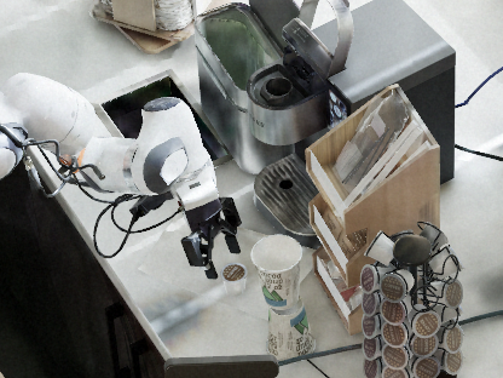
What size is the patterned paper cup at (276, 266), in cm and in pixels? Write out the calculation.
True span ~ 13.2 cm
Edge pixels: (276, 235), (276, 309)
Span in pixels = 309 - 235 = 74 px
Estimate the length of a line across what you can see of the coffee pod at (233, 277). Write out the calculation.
True span ~ 6.1 cm
Edge pixels: (233, 263), (233, 296)
Span in pixels = 296 - 263 = 33 px
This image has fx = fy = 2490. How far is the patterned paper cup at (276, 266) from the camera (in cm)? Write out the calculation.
Distance from the camera = focal length * true span / span in pixels = 2490 * 13.2 / 74 = 444.2 cm
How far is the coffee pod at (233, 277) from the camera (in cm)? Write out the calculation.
Distance from the camera = focal length * true span / span in pixels = 2490 * 6.1 / 33 = 460.3 cm
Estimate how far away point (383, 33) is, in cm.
447.7
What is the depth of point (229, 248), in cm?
451.6
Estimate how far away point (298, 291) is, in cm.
433.1
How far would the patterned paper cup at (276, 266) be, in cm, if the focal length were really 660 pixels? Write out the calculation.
Distance from the camera = focal length * true span / span in pixels = 660 * 13.2 / 74 = 117.7 cm
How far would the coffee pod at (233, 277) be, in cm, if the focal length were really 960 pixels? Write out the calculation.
Distance from the camera = focal length * true span / span in pixels = 960 * 6.1 / 33 = 177.5 cm
